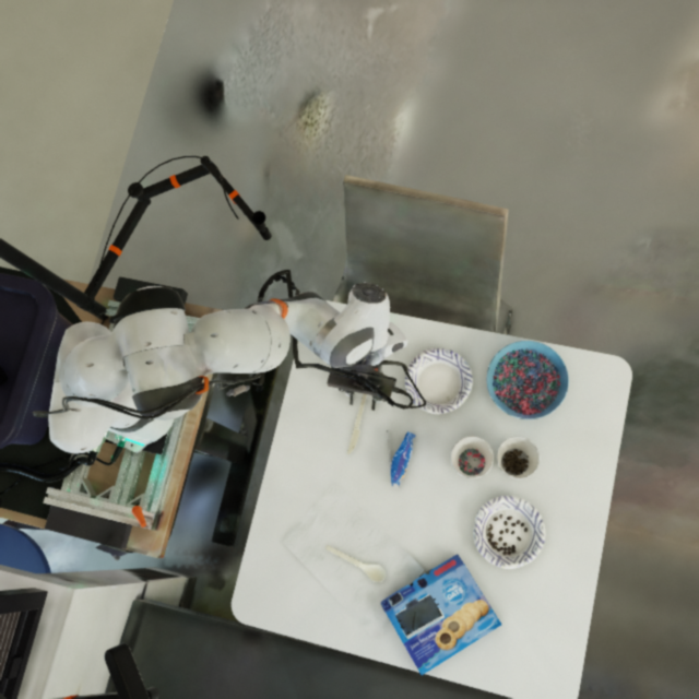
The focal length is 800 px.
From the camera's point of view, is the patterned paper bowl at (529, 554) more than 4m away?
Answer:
Nope
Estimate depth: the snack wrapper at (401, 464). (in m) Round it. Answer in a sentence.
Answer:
It's about 1.8m away.
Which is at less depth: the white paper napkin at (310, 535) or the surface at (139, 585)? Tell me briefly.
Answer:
Should be the white paper napkin at (310, 535).
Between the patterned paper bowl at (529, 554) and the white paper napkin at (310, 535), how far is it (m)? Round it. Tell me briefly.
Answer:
Around 0.5m.
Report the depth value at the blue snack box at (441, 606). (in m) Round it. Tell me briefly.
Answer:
1.7m or so.
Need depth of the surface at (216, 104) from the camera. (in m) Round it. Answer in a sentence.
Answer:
I'd estimate 3.0m.
